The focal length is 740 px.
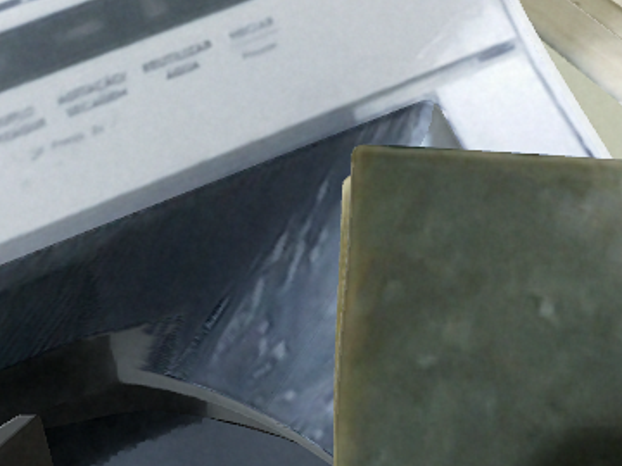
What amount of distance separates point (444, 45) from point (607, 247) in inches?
3.39

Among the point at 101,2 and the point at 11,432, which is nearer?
the point at 11,432

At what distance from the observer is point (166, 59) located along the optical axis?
0.736 ft

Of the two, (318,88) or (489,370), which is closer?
(489,370)

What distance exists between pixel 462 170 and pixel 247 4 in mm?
91

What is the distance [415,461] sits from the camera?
159mm

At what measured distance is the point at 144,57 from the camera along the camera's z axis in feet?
0.735

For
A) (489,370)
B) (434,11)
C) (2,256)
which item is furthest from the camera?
(434,11)

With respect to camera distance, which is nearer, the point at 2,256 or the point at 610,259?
the point at 610,259

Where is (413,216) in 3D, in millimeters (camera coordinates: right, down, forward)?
(25, -4, 181)

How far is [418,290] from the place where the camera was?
17.4cm

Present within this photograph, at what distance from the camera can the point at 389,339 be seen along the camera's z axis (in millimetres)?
169

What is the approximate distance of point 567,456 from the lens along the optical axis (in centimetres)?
15.8

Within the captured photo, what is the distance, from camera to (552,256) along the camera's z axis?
0.176 m

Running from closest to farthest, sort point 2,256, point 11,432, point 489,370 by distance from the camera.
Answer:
point 11,432 < point 489,370 < point 2,256

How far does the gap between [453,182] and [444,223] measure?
0.46 inches

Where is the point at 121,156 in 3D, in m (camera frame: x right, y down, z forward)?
(-0.055, -0.022, 0.217)

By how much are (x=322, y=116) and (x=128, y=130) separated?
0.057 meters

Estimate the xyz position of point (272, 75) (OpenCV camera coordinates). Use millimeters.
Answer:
(-12, -48, 224)

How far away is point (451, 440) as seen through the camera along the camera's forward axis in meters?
0.160

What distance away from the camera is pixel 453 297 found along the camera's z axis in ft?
0.567

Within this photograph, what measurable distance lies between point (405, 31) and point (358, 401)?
12.0 cm

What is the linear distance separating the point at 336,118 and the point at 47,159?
0.085m
